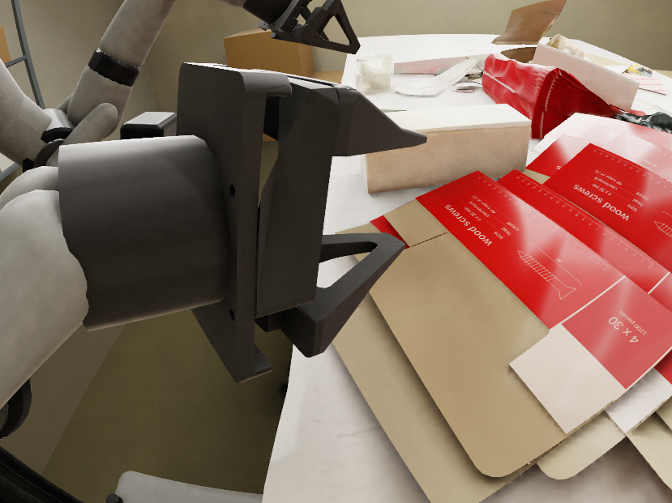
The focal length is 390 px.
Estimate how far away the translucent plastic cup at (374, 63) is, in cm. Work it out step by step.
True size ≈ 8.4 cm
Opposite edges: (357, 65), (392, 62)
Size in pixels = √((392 − 357)² + (65 − 62)²) = 35 px
Depth = focal length × true size / size in pixels = 390 × 8.4 / 35 = 93.6 cm
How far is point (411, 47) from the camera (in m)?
1.47
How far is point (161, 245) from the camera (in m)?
0.09
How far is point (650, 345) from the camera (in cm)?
21.5
